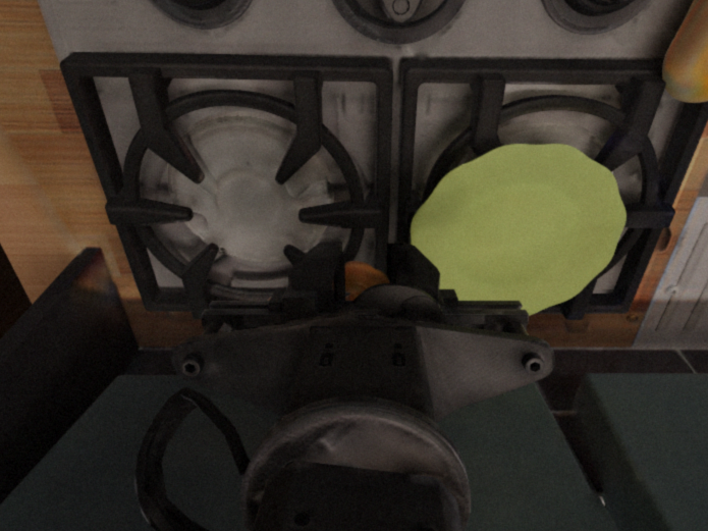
### Please report the distance between the lens and the spot at pixel (659, 405).
~8.8 inches.

### What's the depth to the spot at pixel (60, 164)?
~9.2 inches.

### Depth of the spot at pixel (287, 462) from the viewer?
~3.0 inches.

### Next: the spot at pixel (700, 330) or the spot at pixel (69, 10), which is closer to the camera?
The spot at pixel (69, 10).

### Between the spot at pixel (287, 462) and the spot at pixel (60, 164), what's the distance?
~8.9 inches.

